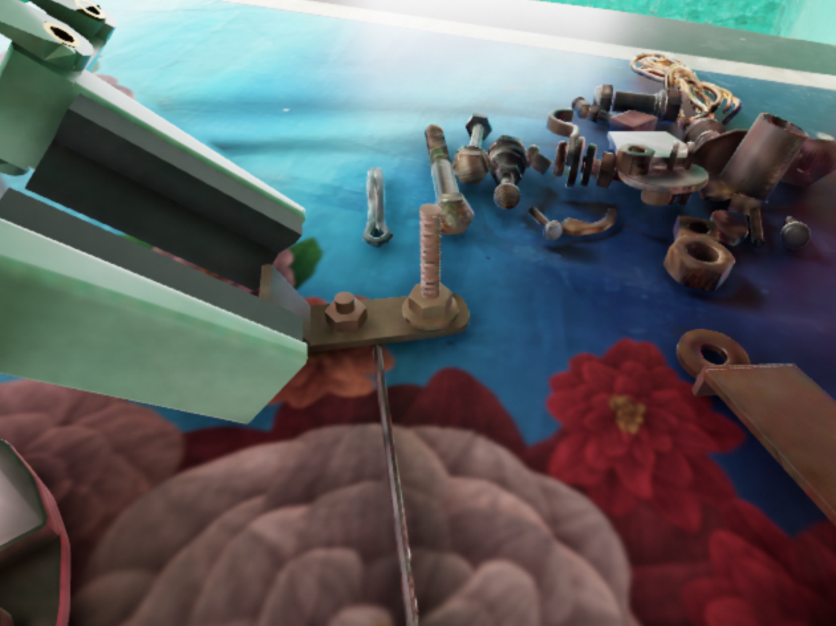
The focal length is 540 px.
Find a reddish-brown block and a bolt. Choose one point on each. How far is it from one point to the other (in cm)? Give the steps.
Reddish-brown block: pixel (624, 125), depth ~ 23.3 cm
Bolt: pixel (507, 147), depth ~ 19.1 cm
Gap in the image plane ~ 5.6 cm
Depth gap = 23.3 - 19.1 = 4.2 cm
Distance = sqrt(gap in the image plane**2 + depth gap**2) = sqrt(5.6**2 + 4.2**2) = 7.0 cm
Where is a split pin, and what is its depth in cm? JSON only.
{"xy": [377, 198], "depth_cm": 18.0}
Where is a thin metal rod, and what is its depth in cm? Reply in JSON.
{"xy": [412, 606], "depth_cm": 8.9}
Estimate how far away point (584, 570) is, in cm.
9.8
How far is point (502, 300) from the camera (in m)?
0.152
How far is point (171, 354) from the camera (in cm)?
9.2
